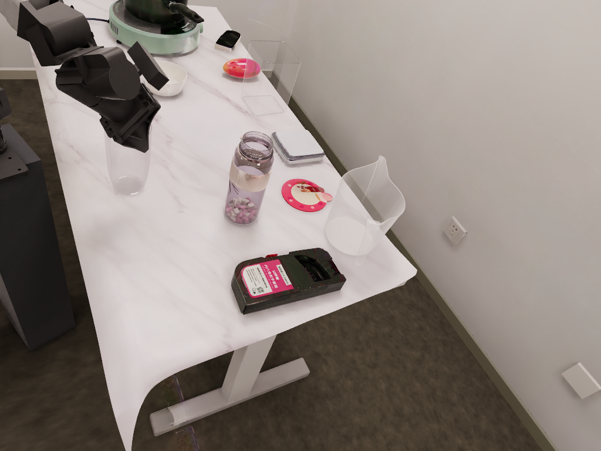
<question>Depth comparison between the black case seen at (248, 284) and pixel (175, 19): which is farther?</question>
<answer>pixel (175, 19)</answer>
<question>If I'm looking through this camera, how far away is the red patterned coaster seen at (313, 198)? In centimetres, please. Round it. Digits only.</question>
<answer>106</answer>
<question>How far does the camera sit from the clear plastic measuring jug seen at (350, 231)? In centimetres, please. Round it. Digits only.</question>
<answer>91</answer>
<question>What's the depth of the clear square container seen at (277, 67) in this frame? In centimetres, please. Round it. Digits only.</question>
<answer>113</answer>
